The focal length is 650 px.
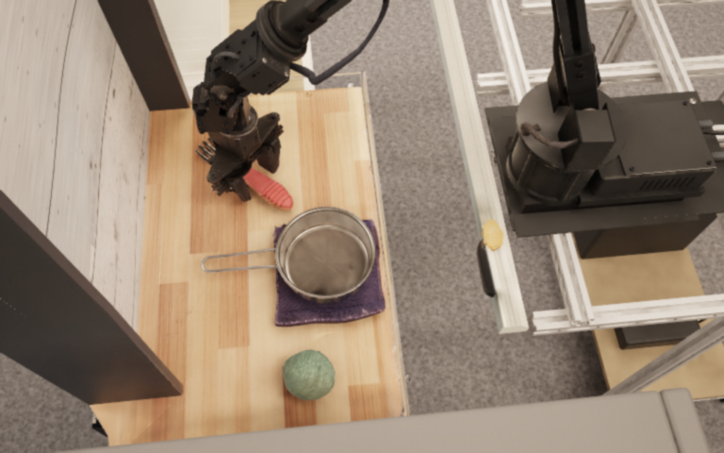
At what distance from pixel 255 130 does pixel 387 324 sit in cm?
23.0

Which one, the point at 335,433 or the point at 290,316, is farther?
the point at 290,316

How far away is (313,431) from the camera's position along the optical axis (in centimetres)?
36.5

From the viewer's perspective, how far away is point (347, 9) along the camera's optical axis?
164.9 cm

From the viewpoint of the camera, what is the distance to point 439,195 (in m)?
1.399

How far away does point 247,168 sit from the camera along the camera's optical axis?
25.41 inches

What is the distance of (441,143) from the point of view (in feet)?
4.794

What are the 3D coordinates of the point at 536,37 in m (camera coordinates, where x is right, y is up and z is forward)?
(0.436, 0.471, 1.609)

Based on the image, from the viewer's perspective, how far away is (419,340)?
4.105 ft

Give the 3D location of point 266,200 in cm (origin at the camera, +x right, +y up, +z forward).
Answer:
(-10.2, 2.8, 69.0)

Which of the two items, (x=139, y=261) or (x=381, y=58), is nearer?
(x=139, y=261)

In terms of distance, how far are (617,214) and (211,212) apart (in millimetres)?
436

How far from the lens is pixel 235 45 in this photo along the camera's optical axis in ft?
1.699

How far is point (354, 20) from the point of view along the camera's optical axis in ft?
5.358

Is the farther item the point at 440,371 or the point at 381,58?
the point at 381,58

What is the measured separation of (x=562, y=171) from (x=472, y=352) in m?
0.695

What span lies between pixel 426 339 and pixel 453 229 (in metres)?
0.248

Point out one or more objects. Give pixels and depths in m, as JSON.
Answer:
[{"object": "silver vessel", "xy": [313, 269], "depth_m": 0.657}, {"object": "fork", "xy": [255, 177], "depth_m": 0.697}]
